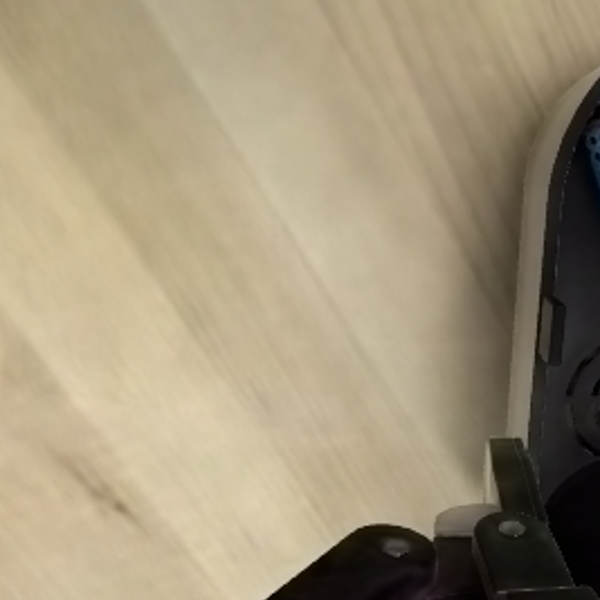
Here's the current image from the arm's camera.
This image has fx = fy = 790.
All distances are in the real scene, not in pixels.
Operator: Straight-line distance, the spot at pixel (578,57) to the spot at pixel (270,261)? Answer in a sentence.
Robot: The spot at pixel (578,57) and the spot at pixel (270,261) sit about 11.2 cm from each other.
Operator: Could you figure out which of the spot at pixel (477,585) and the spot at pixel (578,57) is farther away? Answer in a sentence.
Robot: Ranking the spot at pixel (477,585) and the spot at pixel (578,57) by depth, the farther comes out as the spot at pixel (578,57).
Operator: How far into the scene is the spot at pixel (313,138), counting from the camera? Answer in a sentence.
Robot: Measured from the camera, the spot at pixel (313,138) is 23.8 cm away.
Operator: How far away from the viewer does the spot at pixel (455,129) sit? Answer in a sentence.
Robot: Measured from the camera, the spot at pixel (455,129) is 23.5 cm away.
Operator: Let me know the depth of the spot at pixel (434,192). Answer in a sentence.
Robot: The spot at pixel (434,192) has a depth from the camera of 23.9 cm.
